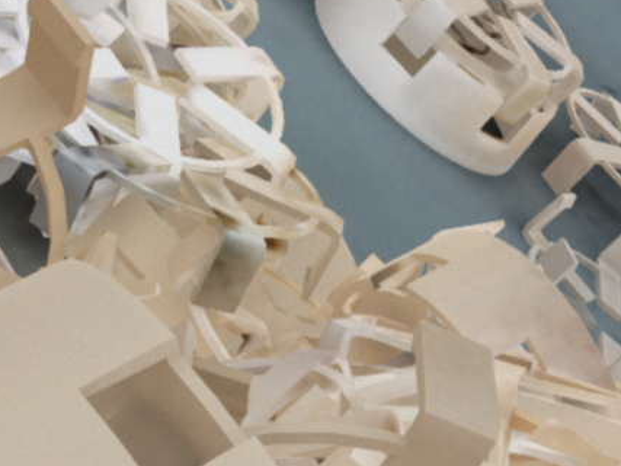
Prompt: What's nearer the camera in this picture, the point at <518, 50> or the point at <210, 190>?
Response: the point at <210, 190>

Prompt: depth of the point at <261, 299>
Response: 46.3 cm

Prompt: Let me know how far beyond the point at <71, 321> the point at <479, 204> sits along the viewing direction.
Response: 41.6 cm

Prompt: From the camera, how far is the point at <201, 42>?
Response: 50.6 cm

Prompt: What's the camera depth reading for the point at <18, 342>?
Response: 22.1 cm

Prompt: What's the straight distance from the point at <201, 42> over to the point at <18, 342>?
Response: 28.8 cm

